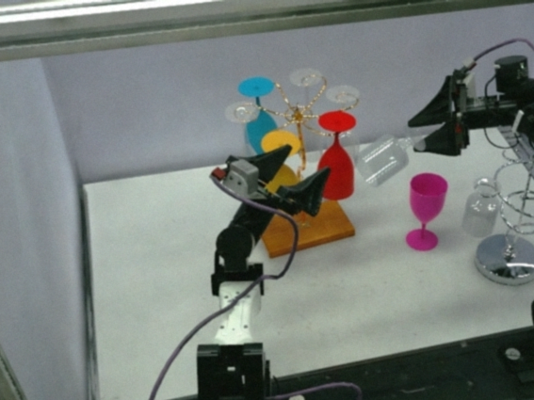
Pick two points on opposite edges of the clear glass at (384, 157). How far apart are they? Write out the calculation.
True span ≈ 12.8 cm
Edge pixels: (361, 174), (419, 132)
Span in pixels = √((419 - 361)² + (174 - 132)²) = 72 px
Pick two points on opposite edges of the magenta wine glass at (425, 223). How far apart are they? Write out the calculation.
True span ≈ 18.3 cm
Edge pixels: (424, 251), (429, 173)
Span in pixels = √((429 - 424)² + (251 - 173)²) = 78 px
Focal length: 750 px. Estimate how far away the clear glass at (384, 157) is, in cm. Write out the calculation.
Distance = focal length · true span / span in pixels = 750 · 12.8 / 72 = 133.3 cm
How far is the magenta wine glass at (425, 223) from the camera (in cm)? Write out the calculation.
Distance = focal length · true span / span in pixels = 750 · 18.3 / 78 = 176.0 cm
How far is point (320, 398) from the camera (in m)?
1.433
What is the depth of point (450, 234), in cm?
176.2
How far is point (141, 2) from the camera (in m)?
0.542
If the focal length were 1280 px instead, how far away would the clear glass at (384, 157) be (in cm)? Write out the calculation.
Distance = focal length · true span / span in pixels = 1280 · 12.8 / 72 = 227.6 cm
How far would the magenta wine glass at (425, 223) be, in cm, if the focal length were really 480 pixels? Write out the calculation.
Distance = focal length · true span / span in pixels = 480 · 18.3 / 78 = 112.6 cm
